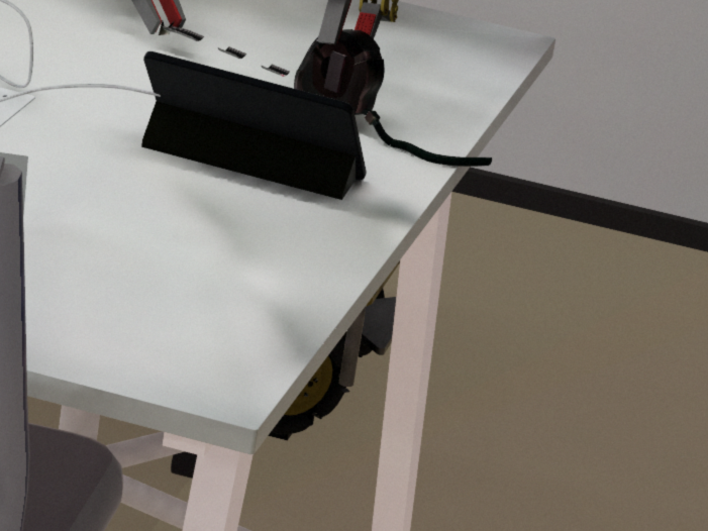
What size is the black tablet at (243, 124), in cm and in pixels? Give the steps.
Physical span ≈ 23.2 cm
Edge pixels: (155, 101), (363, 156)
Span in pixels = √((363 - 155)² + (156 - 101)²) = 215 px
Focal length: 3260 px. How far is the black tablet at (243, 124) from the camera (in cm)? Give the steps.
Distance = focal length · physical span / span in pixels = 3260 · 23.2 / 215 = 351.8 cm
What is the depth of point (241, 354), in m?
2.99
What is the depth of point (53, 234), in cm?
317.0
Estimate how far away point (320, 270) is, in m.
3.19
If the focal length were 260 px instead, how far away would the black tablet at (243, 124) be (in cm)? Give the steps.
Distance = focal length · physical span / span in pixels = 260 · 23.2 / 215 = 28.1 cm
